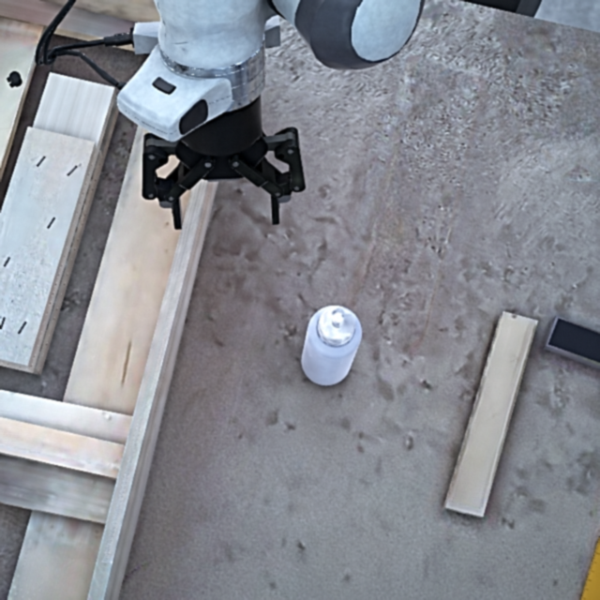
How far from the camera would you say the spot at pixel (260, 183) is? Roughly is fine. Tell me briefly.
I'd say 1.1 m.

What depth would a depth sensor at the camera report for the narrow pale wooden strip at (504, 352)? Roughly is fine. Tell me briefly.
Its depth is about 1.3 m.

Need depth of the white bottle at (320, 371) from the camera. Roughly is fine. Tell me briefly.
1.2 m from the camera.

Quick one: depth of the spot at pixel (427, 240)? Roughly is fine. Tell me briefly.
The spot at pixel (427, 240) sits about 1.4 m away.

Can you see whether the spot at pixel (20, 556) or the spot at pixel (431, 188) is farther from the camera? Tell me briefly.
My answer is the spot at pixel (431, 188).

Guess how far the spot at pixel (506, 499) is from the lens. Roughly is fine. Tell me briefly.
1.3 m from the camera.

